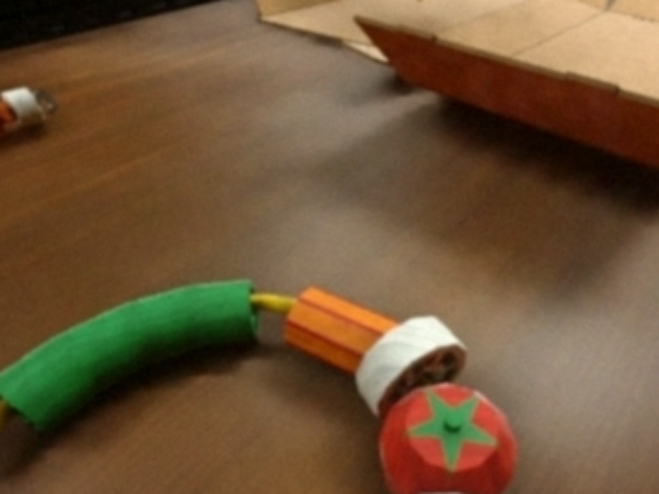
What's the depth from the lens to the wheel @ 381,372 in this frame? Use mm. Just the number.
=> 113
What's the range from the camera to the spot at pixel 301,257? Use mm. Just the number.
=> 195
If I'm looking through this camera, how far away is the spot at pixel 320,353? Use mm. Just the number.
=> 138
